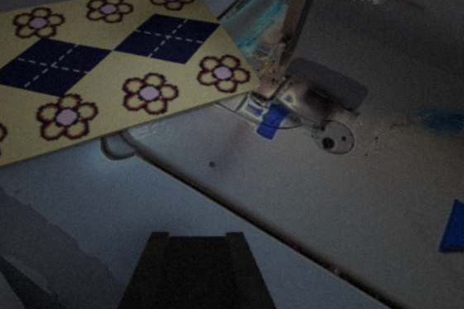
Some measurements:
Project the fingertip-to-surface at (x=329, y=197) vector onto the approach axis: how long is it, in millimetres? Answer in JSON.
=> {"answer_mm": 95}
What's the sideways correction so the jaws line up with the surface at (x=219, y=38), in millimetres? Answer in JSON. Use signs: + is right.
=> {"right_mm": 15}
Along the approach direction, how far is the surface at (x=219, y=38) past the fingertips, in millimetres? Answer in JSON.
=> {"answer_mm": 177}
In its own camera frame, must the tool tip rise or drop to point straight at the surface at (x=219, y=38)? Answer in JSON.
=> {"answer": "up"}
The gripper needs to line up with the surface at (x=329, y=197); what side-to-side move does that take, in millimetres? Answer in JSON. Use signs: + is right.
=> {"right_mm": 69}
